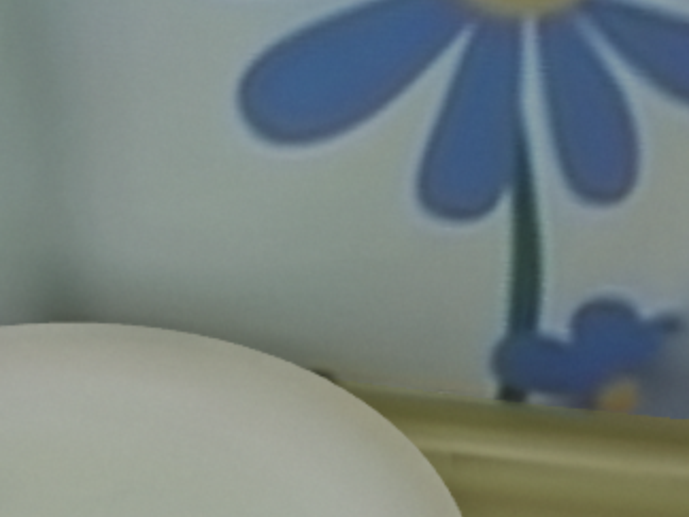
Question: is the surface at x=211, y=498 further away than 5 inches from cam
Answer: yes

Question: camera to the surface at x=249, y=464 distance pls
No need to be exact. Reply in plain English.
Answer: It's about 12 inches away.

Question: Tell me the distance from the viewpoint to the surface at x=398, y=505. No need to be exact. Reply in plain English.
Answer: I'd estimate 11 inches.

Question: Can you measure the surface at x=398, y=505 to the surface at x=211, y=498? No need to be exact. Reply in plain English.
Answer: roughly 2 inches

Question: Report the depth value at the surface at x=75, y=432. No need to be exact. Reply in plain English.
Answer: About 13 inches from the camera.

